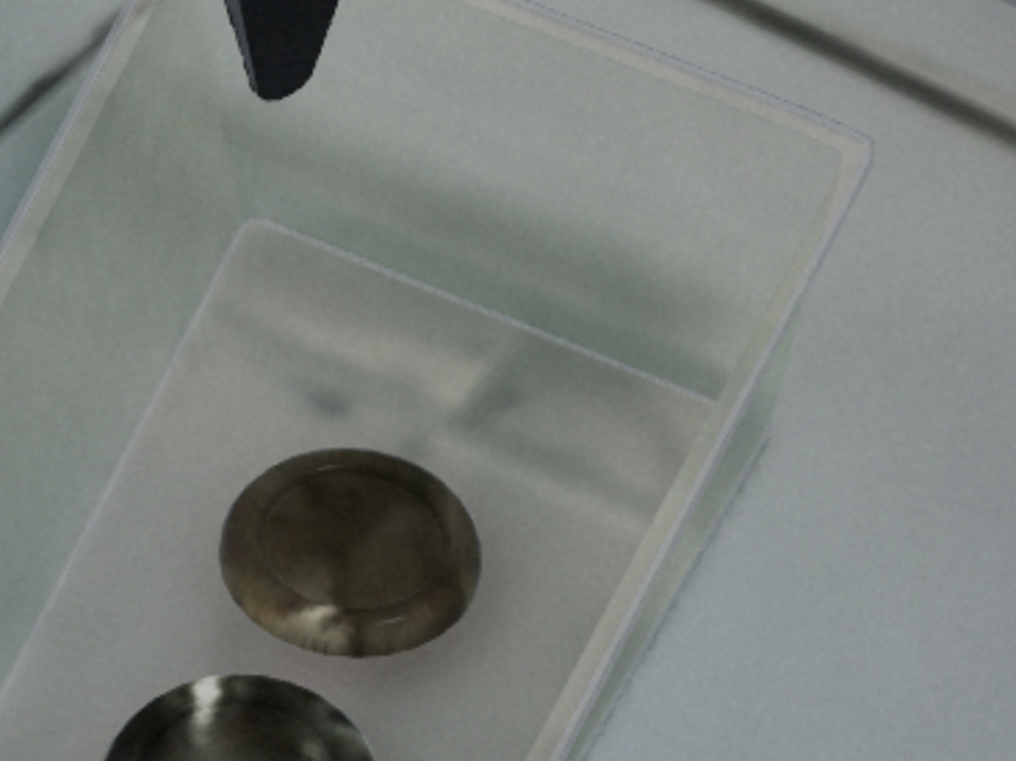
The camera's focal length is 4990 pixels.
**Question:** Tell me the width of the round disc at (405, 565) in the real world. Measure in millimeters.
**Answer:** 43

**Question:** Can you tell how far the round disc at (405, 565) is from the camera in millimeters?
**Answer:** 805

